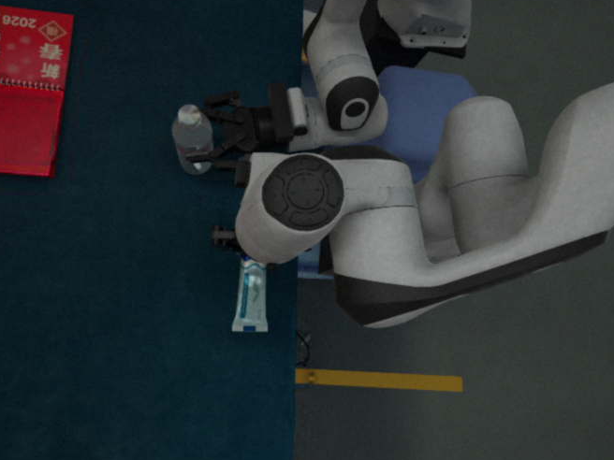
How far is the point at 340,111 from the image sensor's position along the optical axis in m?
0.798

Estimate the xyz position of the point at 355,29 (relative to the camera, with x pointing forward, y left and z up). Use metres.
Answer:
(0.825, -0.077, 0.321)

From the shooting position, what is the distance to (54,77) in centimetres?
94.1

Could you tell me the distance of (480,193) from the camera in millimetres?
676

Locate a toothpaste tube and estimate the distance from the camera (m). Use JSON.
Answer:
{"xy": [251, 287], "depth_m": 0.750}

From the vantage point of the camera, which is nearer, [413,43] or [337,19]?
[337,19]

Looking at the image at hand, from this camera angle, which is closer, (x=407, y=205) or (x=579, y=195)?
(x=579, y=195)

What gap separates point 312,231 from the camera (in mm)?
449

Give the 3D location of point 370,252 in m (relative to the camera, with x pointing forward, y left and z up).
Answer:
(0.491, -0.060, -0.022)

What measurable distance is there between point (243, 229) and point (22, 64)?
0.652 meters

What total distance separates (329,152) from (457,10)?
0.730 metres

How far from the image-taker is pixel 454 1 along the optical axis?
1.051 m

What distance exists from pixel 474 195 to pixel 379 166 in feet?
0.771

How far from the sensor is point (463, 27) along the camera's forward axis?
110.8 cm

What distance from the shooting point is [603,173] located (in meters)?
0.410

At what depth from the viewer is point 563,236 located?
432 millimetres

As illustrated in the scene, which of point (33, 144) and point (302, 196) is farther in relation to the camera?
point (33, 144)

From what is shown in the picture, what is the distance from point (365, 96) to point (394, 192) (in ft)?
1.081
